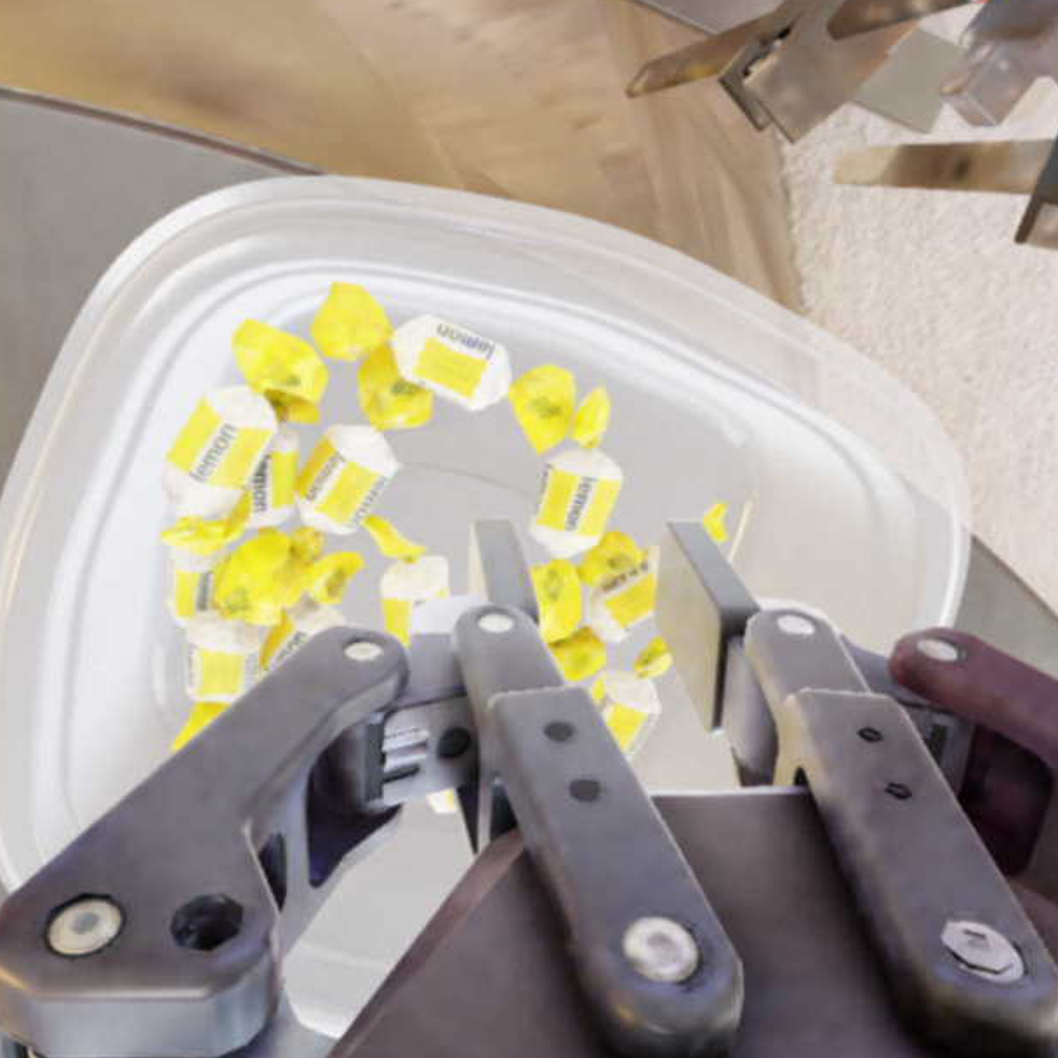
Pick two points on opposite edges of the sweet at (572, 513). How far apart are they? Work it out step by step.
Actual size ≈ 1.6 cm
Edges: (537, 503), (606, 524)
Size in pixels = √((606 - 537)² + (524 - 503)²) = 72 px
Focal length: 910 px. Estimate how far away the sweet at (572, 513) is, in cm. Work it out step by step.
Depth = focal length · actual size / size in pixels = 910 · 1.6 / 72 = 20.2 cm
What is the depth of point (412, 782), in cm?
11.9
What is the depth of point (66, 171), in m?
0.186
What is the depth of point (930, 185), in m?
0.369
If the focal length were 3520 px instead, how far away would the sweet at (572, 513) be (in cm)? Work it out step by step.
Depth = focal length · actual size / size in pixels = 3520 · 1.6 / 72 = 78.2 cm
